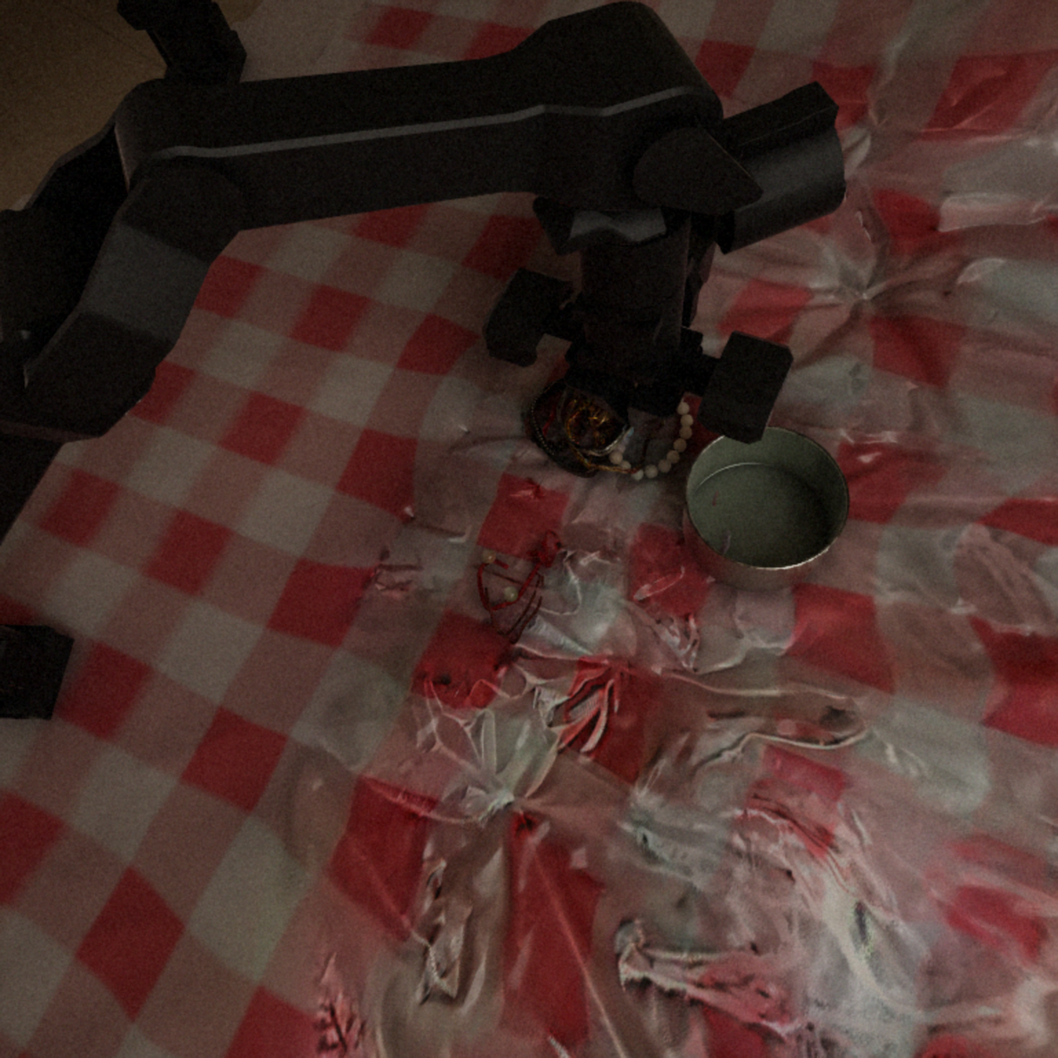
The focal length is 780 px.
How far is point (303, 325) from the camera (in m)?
0.664
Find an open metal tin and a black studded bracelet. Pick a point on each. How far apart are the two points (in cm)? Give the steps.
Open metal tin: pixel (779, 481), depth: about 54.8 cm
Black studded bracelet: pixel (575, 470), depth: about 56.6 cm
Gap in the image plane: about 14.2 cm
Depth gap = 56.6 - 54.8 = 1.8 cm
Straight-line distance = sqrt(gap in the image plane^2 + depth gap^2) = sqrt(14.2^2 + 1.8^2) = 14.3 cm
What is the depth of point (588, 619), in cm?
53.0
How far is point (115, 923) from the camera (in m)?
0.494
